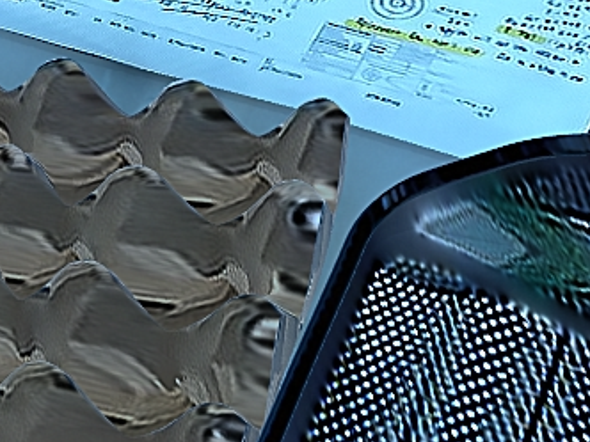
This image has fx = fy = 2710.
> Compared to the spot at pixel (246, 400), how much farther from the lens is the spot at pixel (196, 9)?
182 mm
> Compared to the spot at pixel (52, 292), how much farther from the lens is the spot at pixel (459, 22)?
162 mm
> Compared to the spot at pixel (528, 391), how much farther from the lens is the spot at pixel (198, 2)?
364 mm
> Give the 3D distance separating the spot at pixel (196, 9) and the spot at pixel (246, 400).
237 mm
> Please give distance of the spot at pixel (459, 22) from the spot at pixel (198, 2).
109 mm
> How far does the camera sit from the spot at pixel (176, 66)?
1104 mm
